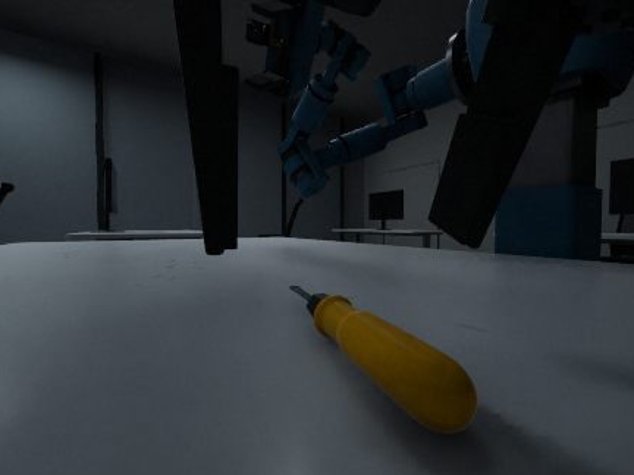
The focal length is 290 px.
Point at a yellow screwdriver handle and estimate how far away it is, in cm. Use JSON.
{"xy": [418, 378], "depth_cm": 7.0}
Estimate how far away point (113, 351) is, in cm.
11.7
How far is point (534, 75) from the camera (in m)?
0.080
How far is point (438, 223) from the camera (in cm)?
11.3
